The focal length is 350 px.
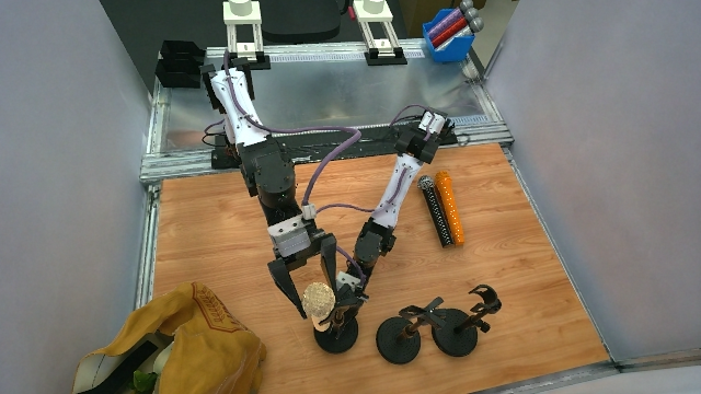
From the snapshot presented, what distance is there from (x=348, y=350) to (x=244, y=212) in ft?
1.556

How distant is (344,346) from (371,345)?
0.071 m

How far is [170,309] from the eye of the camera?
0.715 meters

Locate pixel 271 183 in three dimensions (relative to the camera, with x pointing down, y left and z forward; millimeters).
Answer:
(-19, 113, 501)

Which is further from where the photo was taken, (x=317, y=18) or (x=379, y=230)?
(x=317, y=18)

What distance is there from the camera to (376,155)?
1160mm

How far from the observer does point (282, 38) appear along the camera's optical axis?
6.251 ft

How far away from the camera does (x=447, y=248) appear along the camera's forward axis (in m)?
1.010

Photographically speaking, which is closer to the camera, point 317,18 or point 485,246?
point 485,246

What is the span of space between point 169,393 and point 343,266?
19.18 inches

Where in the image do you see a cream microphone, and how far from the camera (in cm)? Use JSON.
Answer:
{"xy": [319, 305], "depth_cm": 50.0}

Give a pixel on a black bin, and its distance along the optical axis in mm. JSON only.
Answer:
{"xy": [182, 68], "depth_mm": 1249}

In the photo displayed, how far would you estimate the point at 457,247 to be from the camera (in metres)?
1.014

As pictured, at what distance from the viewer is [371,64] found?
53.96 inches

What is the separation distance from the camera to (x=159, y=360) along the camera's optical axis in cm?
70.8

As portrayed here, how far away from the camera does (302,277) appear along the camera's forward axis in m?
0.935

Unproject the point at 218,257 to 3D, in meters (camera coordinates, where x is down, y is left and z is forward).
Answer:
(0.163, 0.354, 0.944)

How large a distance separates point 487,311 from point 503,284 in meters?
0.339

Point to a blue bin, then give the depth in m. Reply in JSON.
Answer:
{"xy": [462, 45], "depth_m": 1.371}

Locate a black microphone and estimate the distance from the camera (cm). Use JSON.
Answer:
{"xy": [425, 180], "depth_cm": 106.4}

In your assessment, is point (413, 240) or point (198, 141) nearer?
point (413, 240)
